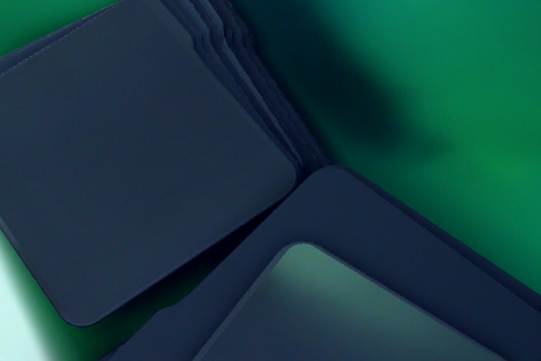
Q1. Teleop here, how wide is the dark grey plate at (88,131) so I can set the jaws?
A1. Approximately 0.127 meters

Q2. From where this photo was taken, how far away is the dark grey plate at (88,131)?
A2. Approximately 0.637 meters

